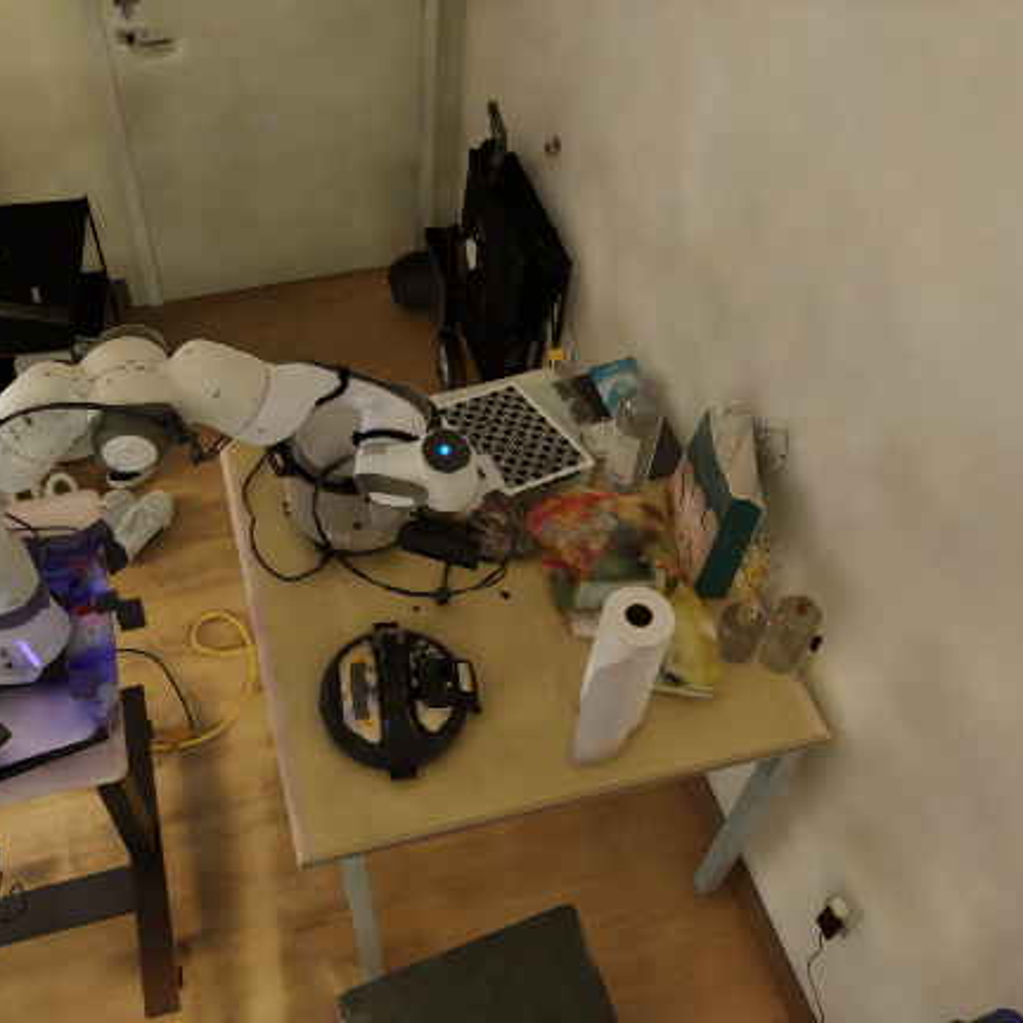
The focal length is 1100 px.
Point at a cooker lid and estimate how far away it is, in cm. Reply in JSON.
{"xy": [422, 706], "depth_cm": 179.3}
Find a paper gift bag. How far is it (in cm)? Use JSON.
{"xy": [702, 519], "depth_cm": 191.6}
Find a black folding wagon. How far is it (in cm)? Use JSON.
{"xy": [500, 304], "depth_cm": 286.7}
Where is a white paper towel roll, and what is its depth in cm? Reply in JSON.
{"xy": [626, 668], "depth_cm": 160.6}
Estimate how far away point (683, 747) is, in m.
1.794
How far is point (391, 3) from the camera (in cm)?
306.1
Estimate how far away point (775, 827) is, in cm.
215.4
